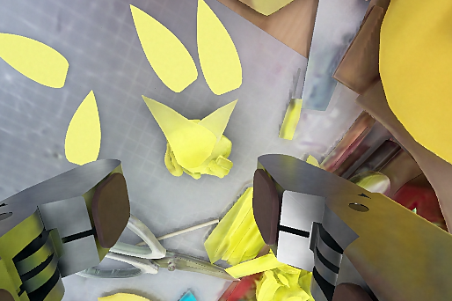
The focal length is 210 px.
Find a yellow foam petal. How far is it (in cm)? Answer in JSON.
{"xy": [46, 65], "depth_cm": 14.7}
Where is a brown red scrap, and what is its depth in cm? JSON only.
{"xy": [345, 143], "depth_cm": 16.4}
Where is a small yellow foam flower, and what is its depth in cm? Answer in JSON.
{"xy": [185, 137], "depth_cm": 13.5}
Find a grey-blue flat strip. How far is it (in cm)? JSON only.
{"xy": [337, 21], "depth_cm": 13.5}
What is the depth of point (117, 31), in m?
0.14
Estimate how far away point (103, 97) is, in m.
0.16
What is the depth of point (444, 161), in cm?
12.8
